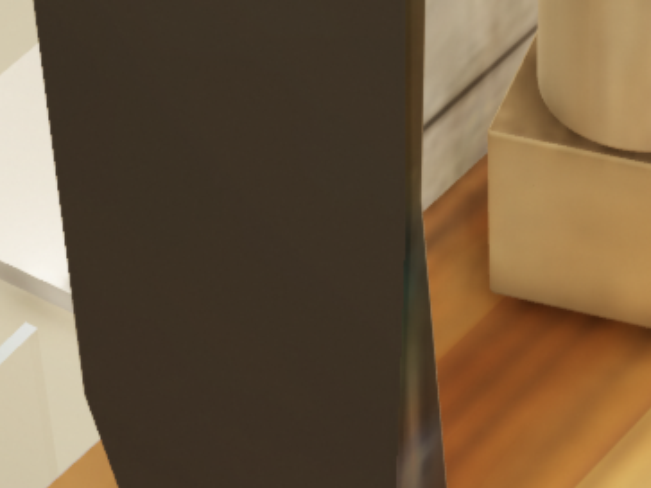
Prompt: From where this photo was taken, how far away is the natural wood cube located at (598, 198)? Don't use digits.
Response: three hundred seventy-seven millimetres

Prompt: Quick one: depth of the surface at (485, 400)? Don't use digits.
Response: three hundred eighty-two millimetres

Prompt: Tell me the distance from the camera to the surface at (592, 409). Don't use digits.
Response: three hundred eighty millimetres

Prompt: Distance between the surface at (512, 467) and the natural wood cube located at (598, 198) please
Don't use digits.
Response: thirty-six millimetres

